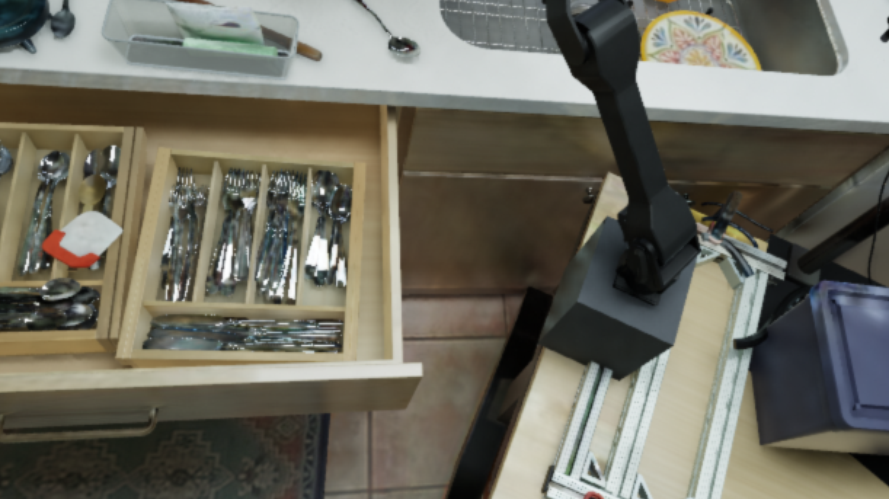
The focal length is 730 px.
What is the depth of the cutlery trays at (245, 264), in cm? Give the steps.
Real size: about 29.9 cm
Opposite edges: (135, 256), (360, 273)
Size in pixels = sqrt((360 - 135)^2 + (273 - 256)^2) = 226 px
Distance from the camera = focal length * real size / size in pixels = 730 * 29.9 / 226 = 96.6 cm
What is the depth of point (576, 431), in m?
1.047
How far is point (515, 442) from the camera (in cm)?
104.6
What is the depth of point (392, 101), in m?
1.046
